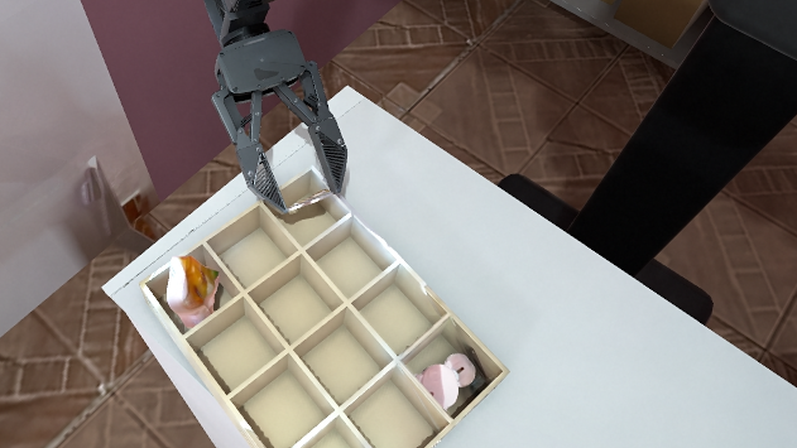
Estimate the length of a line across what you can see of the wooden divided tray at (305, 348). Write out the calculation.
Actual span ~ 22.6 cm
Opposite edges: (229, 419), (400, 256)
Apparent span = sqrt((400 - 229)**2 + (419 - 256)**2) = 236 px
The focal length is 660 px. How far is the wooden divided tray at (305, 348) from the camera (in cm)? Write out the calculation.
Depth = focal length * actual span / apparent span = 660 * 22.6 / 236 = 63.2 cm
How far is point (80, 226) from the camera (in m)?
1.649
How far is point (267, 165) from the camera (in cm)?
63.2
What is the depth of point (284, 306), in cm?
67.5
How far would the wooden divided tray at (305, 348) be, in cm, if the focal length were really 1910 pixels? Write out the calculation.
Depth = focal length * actual span / apparent span = 1910 * 22.6 / 236 = 182.9 cm
